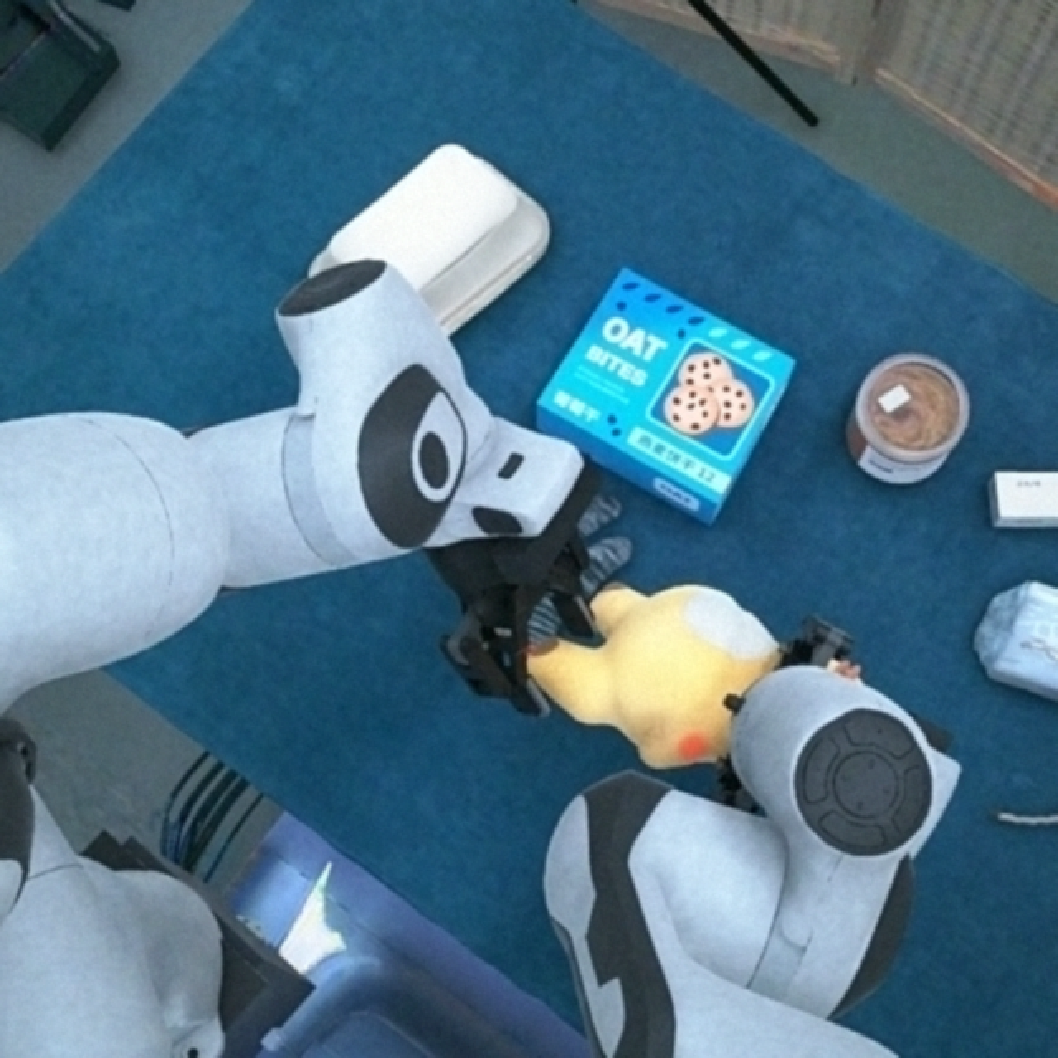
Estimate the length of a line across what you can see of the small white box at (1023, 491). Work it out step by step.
True size ≈ 4.3 cm
Edge pixels: (1023, 472), (1023, 527)
Size in pixels = 527 - 472 = 55 px
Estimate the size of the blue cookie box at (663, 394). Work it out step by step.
True size ≈ 16.4 cm
Edge pixels: (573, 345), (755, 444)
Size in pixels = √((755 - 573)² + (444 - 345)²) = 207 px
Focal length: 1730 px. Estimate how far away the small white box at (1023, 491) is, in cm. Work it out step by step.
Depth = focal length · true size / size in pixels = 1730 · 4.3 / 55 = 135.3 cm
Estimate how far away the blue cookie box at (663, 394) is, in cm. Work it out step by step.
Depth = focal length · true size / size in pixels = 1730 · 16.4 / 207 = 137.1 cm
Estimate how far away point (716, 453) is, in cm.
134.5
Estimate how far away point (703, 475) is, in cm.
133.9
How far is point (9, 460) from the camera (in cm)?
66.9
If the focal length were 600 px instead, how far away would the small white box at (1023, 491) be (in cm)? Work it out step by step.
Depth = focal length · true size / size in pixels = 600 · 4.3 / 55 = 46.9 cm
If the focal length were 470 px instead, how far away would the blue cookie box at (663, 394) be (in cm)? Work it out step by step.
Depth = focal length · true size / size in pixels = 470 · 16.4 / 207 = 37.2 cm
